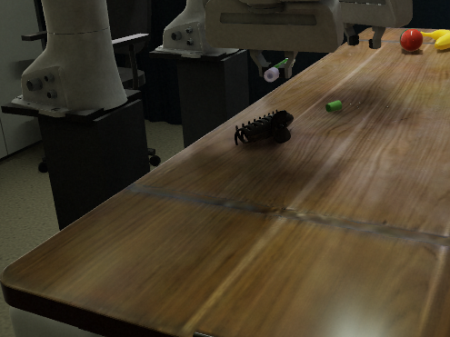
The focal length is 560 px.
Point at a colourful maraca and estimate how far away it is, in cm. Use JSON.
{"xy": [414, 40], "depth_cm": 137.5}
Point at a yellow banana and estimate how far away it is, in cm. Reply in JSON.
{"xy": [445, 41], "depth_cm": 139.6}
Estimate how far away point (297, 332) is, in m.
0.457
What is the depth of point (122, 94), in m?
1.067
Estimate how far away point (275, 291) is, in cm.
50.9
